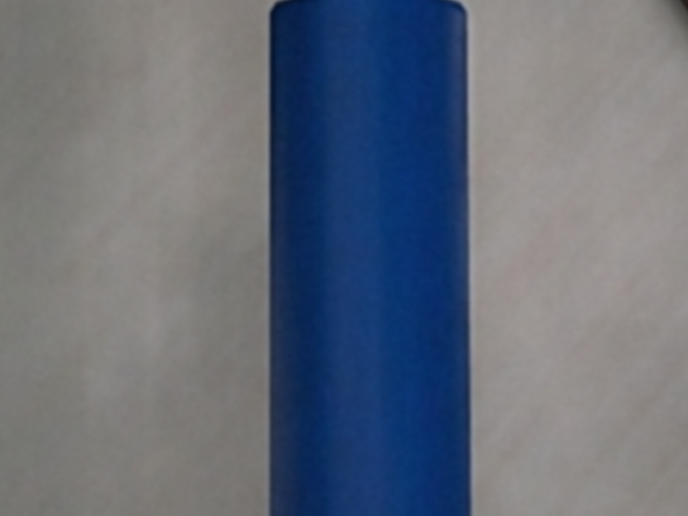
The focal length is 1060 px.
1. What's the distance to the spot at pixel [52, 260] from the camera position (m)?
0.188 meters
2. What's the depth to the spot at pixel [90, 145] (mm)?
189 millimeters
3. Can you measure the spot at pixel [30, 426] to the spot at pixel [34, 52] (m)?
0.066 meters
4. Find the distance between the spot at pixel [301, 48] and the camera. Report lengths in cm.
11.3 centimeters
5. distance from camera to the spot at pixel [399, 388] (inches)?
4.3 inches
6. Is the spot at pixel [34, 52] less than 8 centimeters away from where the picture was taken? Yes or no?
no
